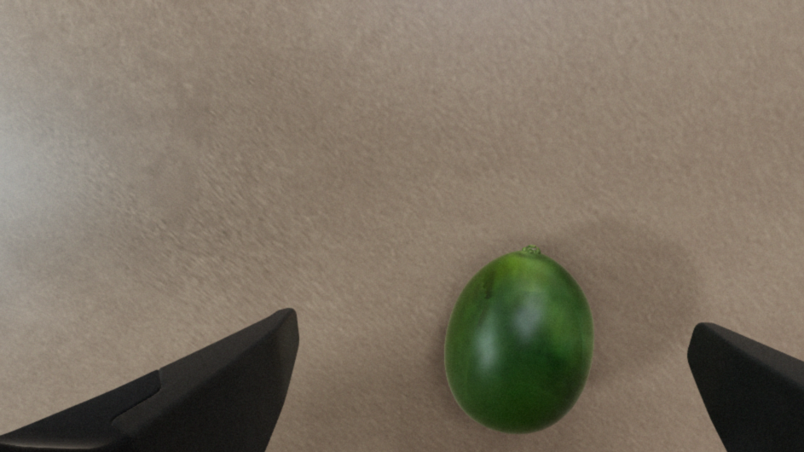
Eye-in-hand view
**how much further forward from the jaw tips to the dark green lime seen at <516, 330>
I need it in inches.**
2.5 in

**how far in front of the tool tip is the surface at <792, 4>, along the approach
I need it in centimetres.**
11.8 cm

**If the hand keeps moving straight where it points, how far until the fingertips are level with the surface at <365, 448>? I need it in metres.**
0.113 m

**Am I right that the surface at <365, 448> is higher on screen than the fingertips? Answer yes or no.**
no

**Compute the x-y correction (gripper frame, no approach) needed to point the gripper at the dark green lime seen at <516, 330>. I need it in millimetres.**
13 mm right and 34 mm down

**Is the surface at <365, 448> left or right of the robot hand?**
left

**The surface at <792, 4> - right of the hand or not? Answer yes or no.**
yes

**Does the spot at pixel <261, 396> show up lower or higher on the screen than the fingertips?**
lower

